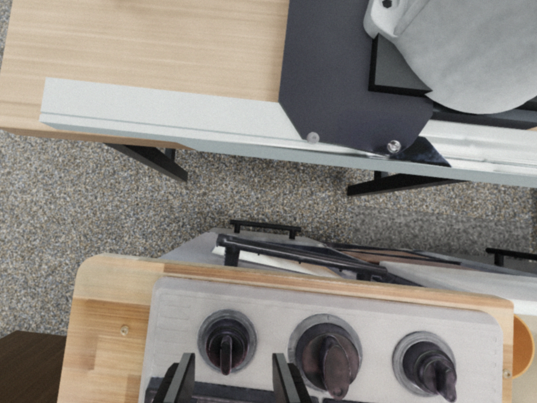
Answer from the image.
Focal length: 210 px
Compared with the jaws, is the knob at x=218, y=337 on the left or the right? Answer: left
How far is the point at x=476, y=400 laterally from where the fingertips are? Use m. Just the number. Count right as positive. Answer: +0.193
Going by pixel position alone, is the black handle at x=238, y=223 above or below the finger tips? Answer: Above
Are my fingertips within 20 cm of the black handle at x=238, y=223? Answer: No
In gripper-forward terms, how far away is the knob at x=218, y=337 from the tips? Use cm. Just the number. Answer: 2.6
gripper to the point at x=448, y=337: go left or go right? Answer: right
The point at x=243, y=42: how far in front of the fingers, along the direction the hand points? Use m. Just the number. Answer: 0.053
